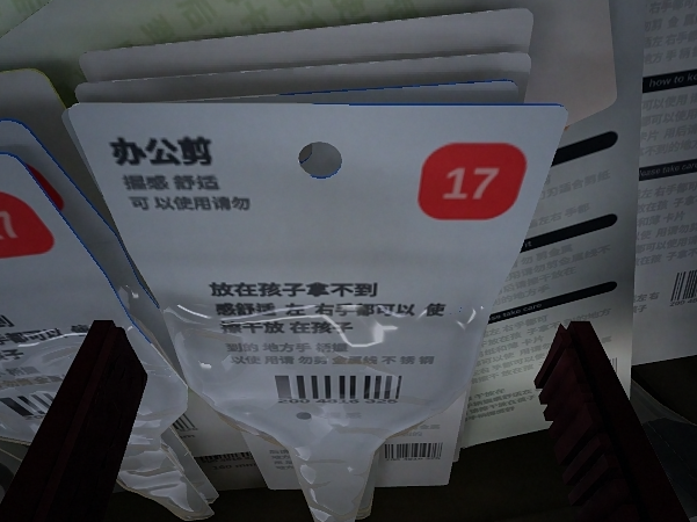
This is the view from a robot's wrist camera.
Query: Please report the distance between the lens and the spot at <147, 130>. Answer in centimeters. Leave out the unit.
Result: 8.5
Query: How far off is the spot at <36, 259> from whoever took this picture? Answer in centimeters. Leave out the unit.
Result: 10.5
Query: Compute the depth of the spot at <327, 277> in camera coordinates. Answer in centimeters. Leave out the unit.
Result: 11.2
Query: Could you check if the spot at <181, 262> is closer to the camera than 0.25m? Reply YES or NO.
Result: YES
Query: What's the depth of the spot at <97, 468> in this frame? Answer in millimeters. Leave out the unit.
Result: 95
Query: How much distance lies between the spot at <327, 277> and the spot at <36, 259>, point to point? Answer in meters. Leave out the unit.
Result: 0.062
